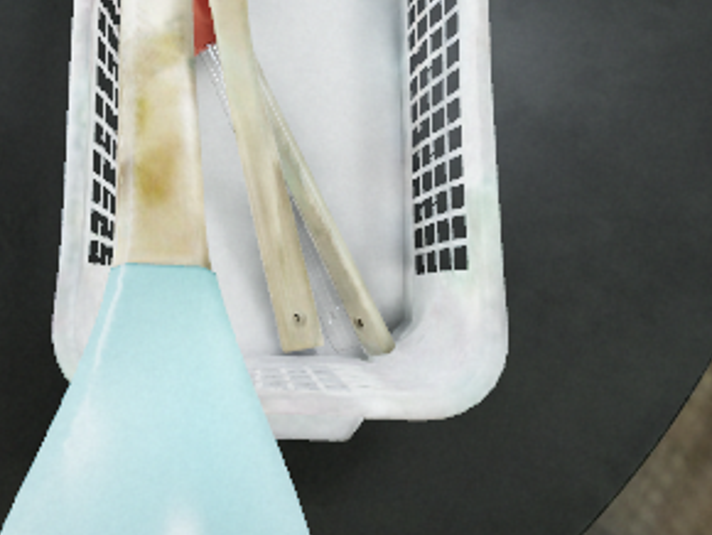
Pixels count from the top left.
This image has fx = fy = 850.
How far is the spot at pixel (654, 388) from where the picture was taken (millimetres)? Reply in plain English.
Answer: In camera coordinates, the spot at pixel (654, 388) has a depth of 524 mm.
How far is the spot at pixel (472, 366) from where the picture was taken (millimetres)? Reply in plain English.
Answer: In camera coordinates, the spot at pixel (472, 366) has a depth of 393 mm.
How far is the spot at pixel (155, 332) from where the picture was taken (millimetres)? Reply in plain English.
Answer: In camera coordinates, the spot at pixel (155, 332) has a depth of 137 mm.
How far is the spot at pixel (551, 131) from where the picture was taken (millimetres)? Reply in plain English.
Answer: In camera coordinates, the spot at pixel (551, 131) has a depth of 523 mm.
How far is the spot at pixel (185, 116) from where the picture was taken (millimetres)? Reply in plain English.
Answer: In camera coordinates, the spot at pixel (185, 116) has a depth of 171 mm.
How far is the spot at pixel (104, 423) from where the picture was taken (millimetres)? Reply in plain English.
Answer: In camera coordinates, the spot at pixel (104, 423) has a depth of 124 mm.
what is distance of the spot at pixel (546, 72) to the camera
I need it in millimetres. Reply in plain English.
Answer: The spot at pixel (546, 72) has a depth from the camera of 525 mm.
